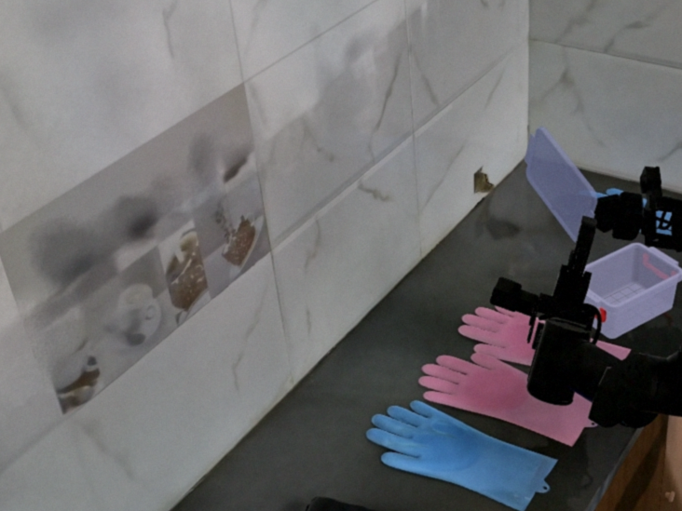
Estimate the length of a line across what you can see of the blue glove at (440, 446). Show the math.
Real size ≈ 32.3 cm
Edges: (371, 422), (545, 482)
Size in the image = sqrt((545 - 371)^2 + (482 - 422)^2) = 184 px
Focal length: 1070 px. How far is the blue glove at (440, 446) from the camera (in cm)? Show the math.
Distance = focal length * real size / size in the image = 1070 * 32.3 / 184 = 187.8 cm
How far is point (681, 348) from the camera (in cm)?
141.8
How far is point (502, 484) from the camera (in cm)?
172.4
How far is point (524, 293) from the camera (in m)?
1.803
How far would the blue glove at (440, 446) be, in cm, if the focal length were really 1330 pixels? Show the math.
Distance = focal length * real size / size in the image = 1330 * 32.3 / 184 = 233.5 cm
